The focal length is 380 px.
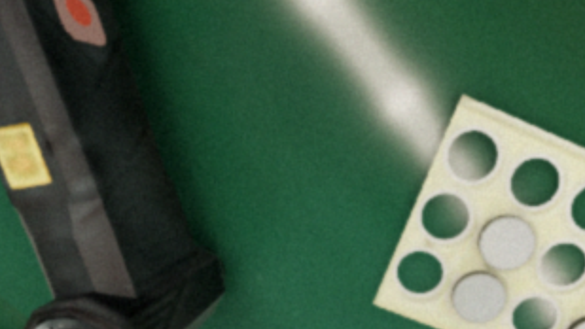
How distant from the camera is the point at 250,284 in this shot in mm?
203

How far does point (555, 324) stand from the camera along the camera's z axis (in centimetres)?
15.3

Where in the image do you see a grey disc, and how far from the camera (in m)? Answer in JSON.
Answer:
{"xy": [479, 299], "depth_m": 0.160}

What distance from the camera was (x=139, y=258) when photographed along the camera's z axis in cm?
15.7

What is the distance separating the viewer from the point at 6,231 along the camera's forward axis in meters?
0.237

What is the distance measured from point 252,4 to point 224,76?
0.032 m

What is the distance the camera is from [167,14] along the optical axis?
0.198 m

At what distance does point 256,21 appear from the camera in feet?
0.611

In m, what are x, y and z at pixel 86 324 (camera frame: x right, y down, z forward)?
(-0.059, 0.051, 0.138)

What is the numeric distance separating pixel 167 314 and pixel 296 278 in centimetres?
6.1

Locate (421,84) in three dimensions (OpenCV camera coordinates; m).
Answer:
(0.058, -0.035, 0.166)

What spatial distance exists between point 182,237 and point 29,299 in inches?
4.29

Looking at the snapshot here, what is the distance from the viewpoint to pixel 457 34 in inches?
6.28

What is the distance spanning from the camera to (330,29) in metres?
0.177

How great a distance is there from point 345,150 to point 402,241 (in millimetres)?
50
